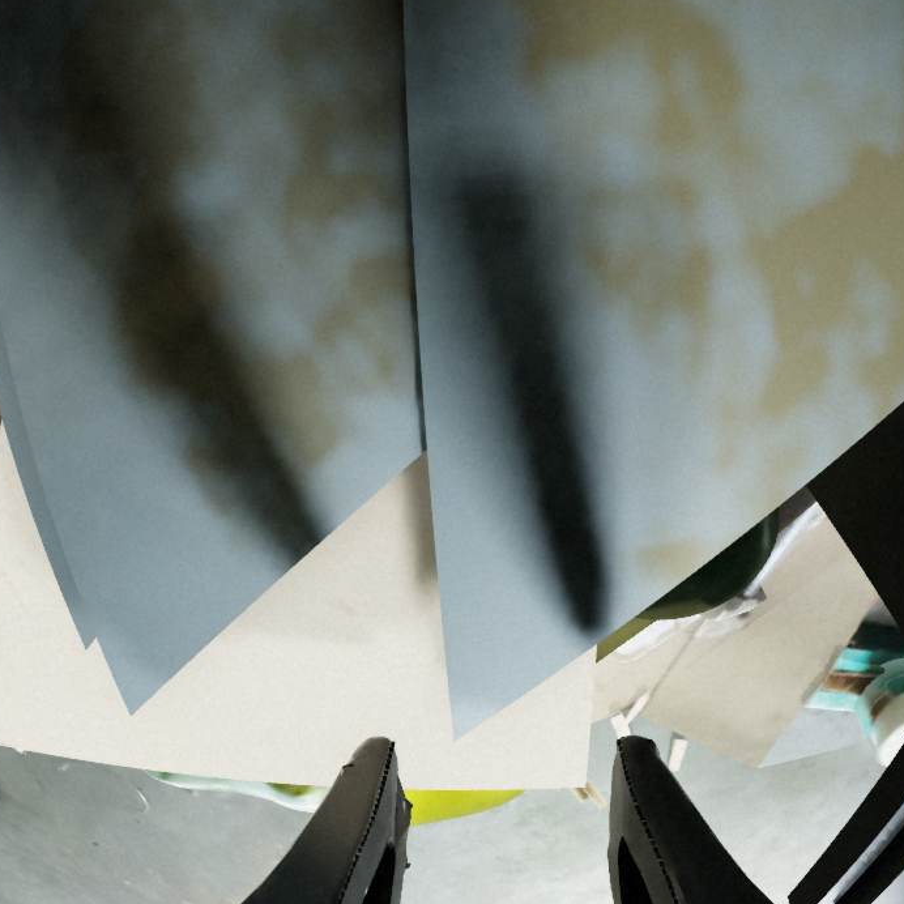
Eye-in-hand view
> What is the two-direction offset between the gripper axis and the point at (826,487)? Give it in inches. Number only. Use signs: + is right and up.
(4.7, -1.4)
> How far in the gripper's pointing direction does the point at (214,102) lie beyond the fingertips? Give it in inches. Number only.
0.5
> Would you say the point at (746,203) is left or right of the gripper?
right
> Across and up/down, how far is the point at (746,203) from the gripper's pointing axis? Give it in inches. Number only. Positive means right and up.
(1.0, 3.0)
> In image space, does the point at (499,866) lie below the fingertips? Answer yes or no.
Yes
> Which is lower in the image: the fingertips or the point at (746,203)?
The fingertips
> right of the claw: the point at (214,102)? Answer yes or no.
No
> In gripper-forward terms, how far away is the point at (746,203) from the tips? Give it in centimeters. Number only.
1.0
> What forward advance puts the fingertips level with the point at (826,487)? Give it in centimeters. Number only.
14.2
